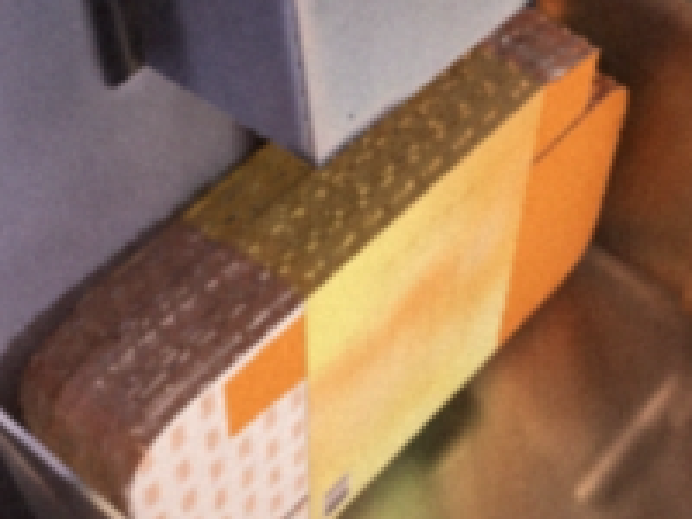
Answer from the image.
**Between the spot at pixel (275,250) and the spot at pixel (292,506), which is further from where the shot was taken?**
the spot at pixel (292,506)

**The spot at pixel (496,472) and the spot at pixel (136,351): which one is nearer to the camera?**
the spot at pixel (136,351)

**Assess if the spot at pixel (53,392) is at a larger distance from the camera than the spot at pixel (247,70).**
yep

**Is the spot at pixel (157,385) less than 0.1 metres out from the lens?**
nope

